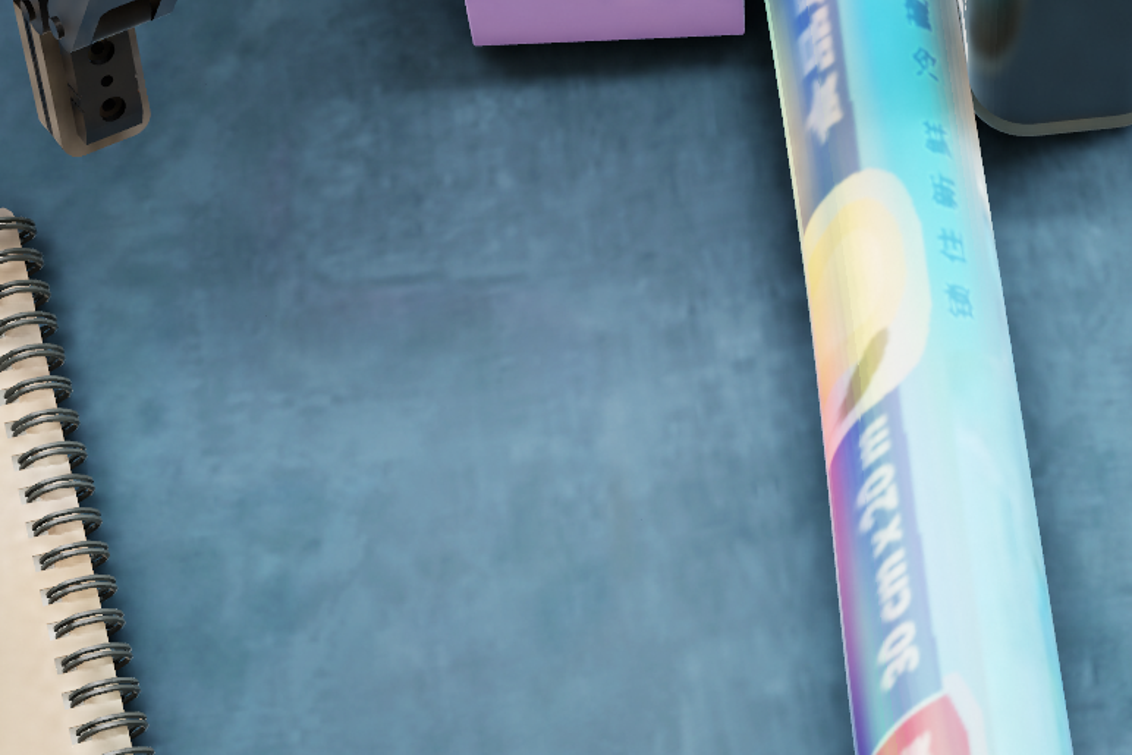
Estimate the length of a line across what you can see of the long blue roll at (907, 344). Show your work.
Physical span ~ 4.5 cm
Edge pixels: (815, 358), (1008, 329)
Span in pixels = sqrt((1008 - 815)**2 + (358 - 329)**2) = 195 px
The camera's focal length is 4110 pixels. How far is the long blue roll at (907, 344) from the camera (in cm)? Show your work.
Depth = focal length * physical span / span in pixels = 4110 * 4.5 / 195 = 94.8 cm
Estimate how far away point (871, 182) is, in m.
0.932
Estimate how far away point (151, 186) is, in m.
0.985
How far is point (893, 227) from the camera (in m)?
0.927
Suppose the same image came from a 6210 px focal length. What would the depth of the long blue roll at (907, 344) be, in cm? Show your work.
Depth = focal length * physical span / span in pixels = 6210 * 4.5 / 195 = 143.3 cm
